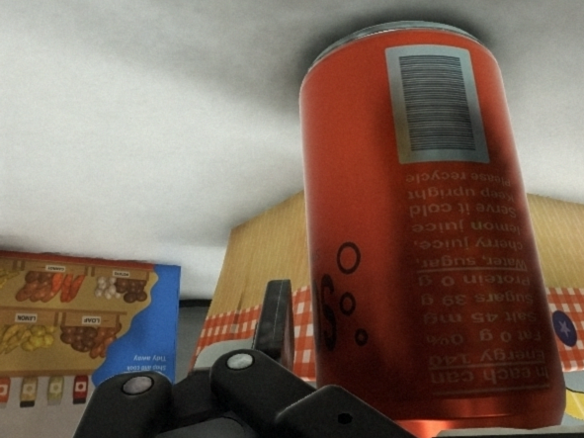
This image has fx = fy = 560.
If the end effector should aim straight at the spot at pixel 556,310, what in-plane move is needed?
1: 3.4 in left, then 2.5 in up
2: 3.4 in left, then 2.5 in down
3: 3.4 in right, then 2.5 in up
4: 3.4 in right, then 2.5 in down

4

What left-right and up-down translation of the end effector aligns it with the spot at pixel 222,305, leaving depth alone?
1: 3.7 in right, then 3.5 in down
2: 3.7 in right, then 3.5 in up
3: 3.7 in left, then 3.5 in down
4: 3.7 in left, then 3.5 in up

3

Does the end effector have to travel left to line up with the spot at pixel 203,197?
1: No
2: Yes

2

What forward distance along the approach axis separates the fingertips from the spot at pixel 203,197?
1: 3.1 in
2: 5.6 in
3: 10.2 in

2

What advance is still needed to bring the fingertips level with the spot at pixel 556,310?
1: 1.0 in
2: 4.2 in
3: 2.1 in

2

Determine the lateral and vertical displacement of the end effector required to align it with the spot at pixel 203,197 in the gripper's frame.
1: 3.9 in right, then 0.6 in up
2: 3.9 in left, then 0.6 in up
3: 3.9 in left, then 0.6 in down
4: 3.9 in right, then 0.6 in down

3

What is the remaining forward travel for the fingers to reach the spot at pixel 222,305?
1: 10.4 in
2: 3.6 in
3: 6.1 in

3

